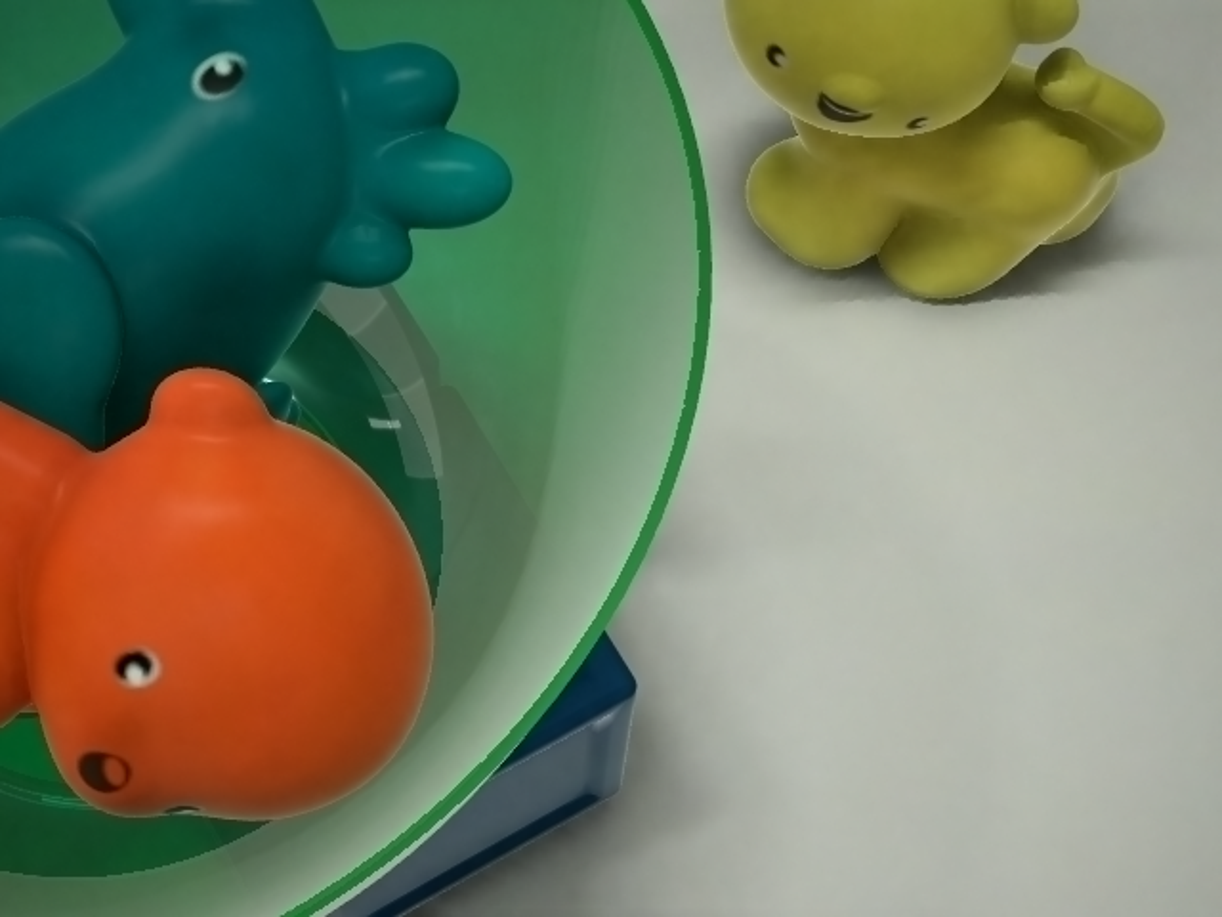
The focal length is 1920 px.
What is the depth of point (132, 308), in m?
0.221
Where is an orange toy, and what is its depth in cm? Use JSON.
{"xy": [134, 589], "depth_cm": 19.7}
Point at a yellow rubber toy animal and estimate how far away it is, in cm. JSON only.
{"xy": [934, 142], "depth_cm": 31.6}
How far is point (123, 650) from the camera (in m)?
0.198
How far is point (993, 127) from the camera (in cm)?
31.6
